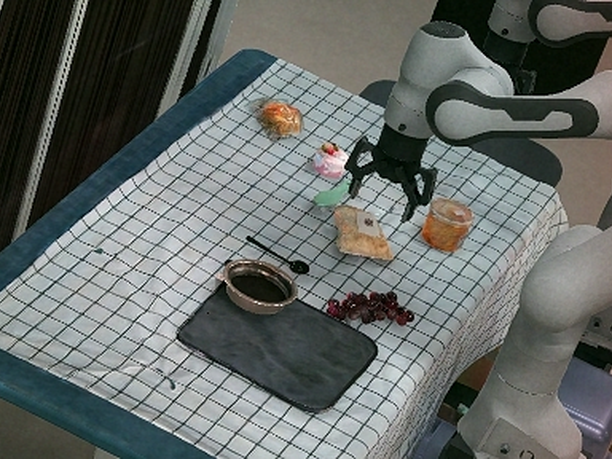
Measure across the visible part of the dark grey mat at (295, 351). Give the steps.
True span ≈ 29.5 cm
Edge pixels: (204, 301), (353, 383)
Apparent span = sqrt((353 - 204)^2 + (383 - 301)^2) = 170 px
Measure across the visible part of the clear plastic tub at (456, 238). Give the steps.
True span ≈ 7.9 cm
Edge pixels: (424, 226), (463, 241)
Apparent span = sqrt((463 - 424)^2 + (241 - 226)^2) = 42 px
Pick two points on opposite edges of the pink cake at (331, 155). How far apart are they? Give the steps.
True span ≈ 6.6 cm
Edge pixels: (327, 176), (334, 143)
Apparent span = sqrt((334 - 327)^2 + (176 - 143)^2) = 34 px
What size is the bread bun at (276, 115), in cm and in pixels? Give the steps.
True span ≈ 10.0 cm
Edge pixels: (262, 97), (293, 136)
Apparent span = sqrt((293 - 262)^2 + (136 - 97)^2) = 50 px
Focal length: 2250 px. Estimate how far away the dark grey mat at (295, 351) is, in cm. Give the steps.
Distance from the camera = focal length * true span / apparent span = 2250 * 29.5 / 170 = 390.4 cm
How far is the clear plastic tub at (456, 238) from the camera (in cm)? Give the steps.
Distance from the camera = focal length * true span / apparent span = 2250 * 7.9 / 42 = 423.2 cm
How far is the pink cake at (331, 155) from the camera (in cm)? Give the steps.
Distance from the camera = focal length * true span / apparent span = 2250 * 6.6 / 34 = 436.8 cm
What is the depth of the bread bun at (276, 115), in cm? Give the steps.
Distance from the camera = focal length * true span / apparent span = 2250 * 10.0 / 50 = 450.0 cm
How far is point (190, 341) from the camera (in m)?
3.720
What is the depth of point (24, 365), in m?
3.554
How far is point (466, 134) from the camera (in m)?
3.388
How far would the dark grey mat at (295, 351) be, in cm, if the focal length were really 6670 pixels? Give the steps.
Distance from the camera = focal length * true span / apparent span = 6670 * 29.5 / 170 = 1157.4 cm
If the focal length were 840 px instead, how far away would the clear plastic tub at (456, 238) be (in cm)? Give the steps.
Distance from the camera = focal length * true span / apparent span = 840 * 7.9 / 42 = 158.0 cm
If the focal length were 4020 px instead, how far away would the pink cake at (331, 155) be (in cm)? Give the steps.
Distance from the camera = focal length * true span / apparent span = 4020 * 6.6 / 34 = 780.4 cm
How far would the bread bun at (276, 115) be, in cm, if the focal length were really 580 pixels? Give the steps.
Distance from the camera = focal length * true span / apparent span = 580 * 10.0 / 50 = 116.0 cm
